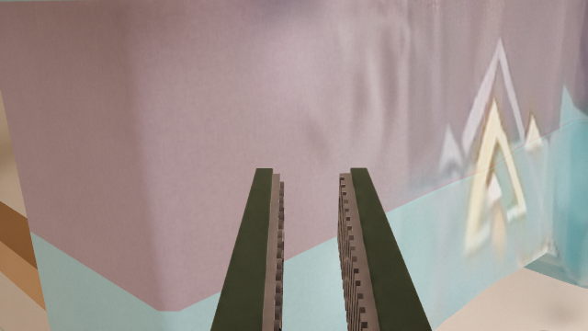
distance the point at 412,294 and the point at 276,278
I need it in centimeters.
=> approximately 3 cm
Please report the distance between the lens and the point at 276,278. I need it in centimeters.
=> approximately 13 cm
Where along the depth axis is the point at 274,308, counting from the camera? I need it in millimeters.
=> approximately 118 mm
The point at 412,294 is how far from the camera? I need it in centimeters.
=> approximately 12 cm
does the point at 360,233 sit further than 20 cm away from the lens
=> no
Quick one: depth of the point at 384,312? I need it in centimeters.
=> approximately 12 cm
